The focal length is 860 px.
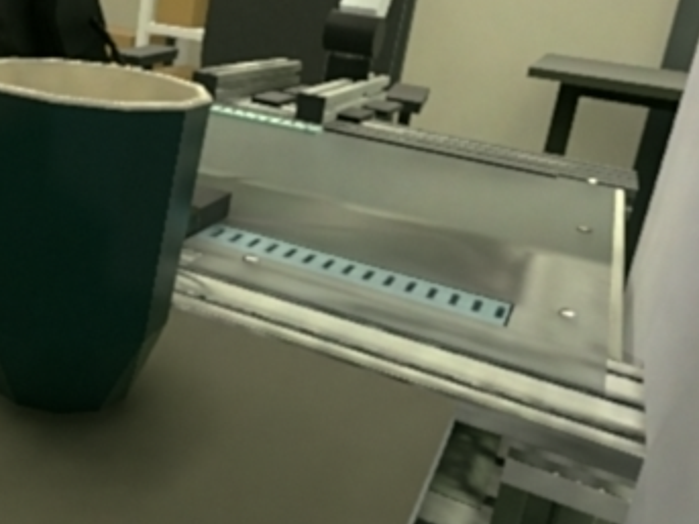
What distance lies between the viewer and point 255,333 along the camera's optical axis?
0.387 m

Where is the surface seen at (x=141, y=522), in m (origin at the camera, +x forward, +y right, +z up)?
(0.247, -0.060, -0.074)

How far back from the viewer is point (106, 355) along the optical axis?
0.278 meters

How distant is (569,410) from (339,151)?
0.445 meters

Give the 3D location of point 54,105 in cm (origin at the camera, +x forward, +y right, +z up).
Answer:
(23.6, -8.6, 4.6)

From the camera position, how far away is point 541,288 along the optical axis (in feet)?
1.714

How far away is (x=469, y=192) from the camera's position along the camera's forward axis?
0.721 m

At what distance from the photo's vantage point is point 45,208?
0.813 feet

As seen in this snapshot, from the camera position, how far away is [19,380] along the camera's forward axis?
0.276 meters

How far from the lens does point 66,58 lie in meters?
0.392

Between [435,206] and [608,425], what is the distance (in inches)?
11.75

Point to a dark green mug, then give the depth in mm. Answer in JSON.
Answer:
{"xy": [37, 174], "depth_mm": 245}

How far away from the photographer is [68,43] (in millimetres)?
389
